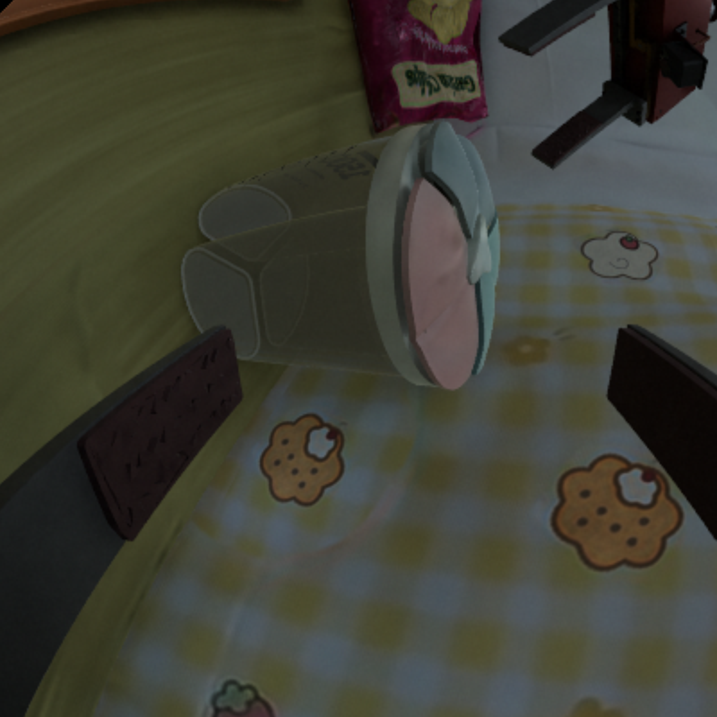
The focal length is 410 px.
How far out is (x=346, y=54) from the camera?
0.328 m

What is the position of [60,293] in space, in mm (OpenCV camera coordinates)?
(-143, -36, 158)

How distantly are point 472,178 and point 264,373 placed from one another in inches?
7.49

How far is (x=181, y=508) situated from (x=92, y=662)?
113mm

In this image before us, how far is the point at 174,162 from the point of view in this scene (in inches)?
8.07

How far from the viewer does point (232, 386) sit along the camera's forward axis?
0.099 metres

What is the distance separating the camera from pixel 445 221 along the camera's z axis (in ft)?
0.493

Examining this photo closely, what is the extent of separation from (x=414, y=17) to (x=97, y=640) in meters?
0.582

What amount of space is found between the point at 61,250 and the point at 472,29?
0.543 meters

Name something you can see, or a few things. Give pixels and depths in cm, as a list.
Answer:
- magenta chips bag [420, 34]: 34.7 cm
- clear compartment jar [354, 255]: 15.5 cm

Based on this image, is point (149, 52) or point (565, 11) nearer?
point (565, 11)

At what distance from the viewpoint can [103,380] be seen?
181mm

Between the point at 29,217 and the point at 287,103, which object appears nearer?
the point at 29,217

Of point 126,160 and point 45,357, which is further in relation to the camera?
point 126,160

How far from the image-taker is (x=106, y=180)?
171 mm

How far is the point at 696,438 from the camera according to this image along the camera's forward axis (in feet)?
0.163

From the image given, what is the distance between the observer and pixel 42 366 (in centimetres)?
15.2

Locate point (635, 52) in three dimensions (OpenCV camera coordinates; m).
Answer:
(0.171, -0.222, 0.177)
